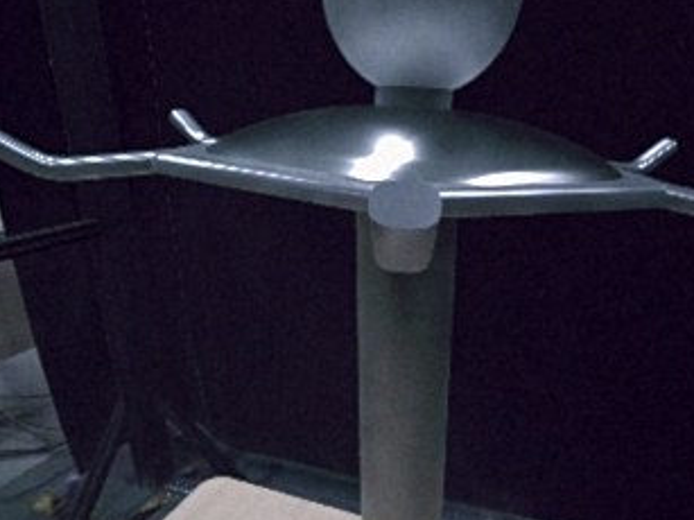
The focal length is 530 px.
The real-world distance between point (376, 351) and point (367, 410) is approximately 14 millimetres.
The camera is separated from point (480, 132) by 75 millimetres.
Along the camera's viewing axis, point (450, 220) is 94 millimetres out.
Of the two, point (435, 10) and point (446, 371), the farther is point (446, 371).
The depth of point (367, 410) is 104 millimetres.
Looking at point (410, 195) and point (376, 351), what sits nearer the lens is point (410, 195).
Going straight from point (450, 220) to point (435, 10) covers 33 millimetres.
